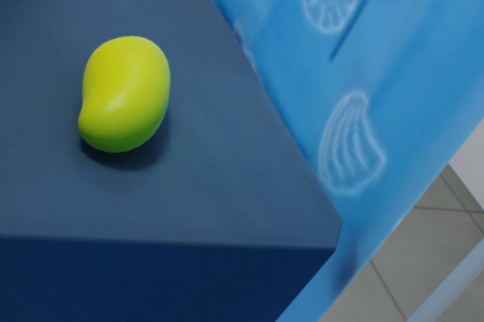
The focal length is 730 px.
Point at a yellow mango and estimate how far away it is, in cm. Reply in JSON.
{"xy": [110, 112], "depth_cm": 50.1}
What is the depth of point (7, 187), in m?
0.455
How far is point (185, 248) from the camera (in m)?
0.505
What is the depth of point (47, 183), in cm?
47.5
